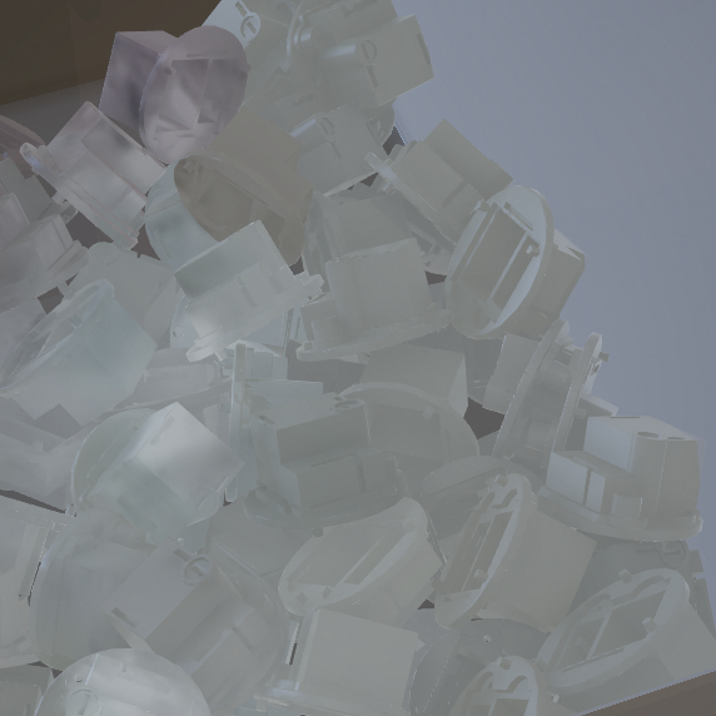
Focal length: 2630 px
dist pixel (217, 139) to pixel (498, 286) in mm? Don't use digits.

sixty-three millimetres

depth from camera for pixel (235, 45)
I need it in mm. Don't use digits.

five hundred thirty-three millimetres

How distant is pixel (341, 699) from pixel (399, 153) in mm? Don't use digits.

one hundred forty millimetres

